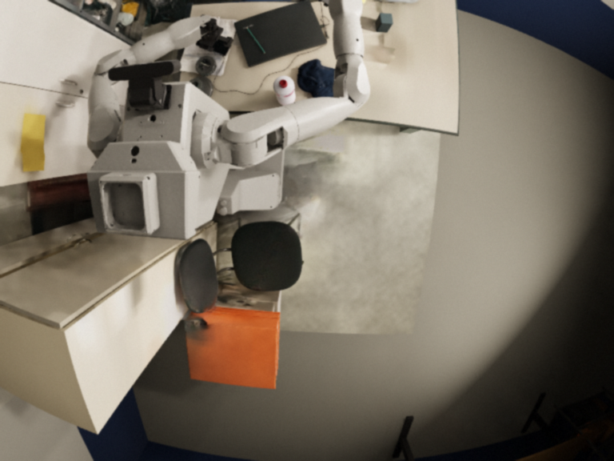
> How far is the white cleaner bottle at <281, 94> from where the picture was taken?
The white cleaner bottle at <281, 94> appears at a camera distance of 112 centimeters.
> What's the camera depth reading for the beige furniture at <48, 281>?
The z-distance from the camera to the beige furniture at <48, 281> is 78 centimeters.
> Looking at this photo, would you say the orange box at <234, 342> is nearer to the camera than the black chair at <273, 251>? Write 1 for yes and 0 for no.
1
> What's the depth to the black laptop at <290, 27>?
The black laptop at <290, 27> sits 124 centimeters from the camera.
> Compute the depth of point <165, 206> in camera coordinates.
Looking through the camera, point <165, 206> is about 63 centimeters away.
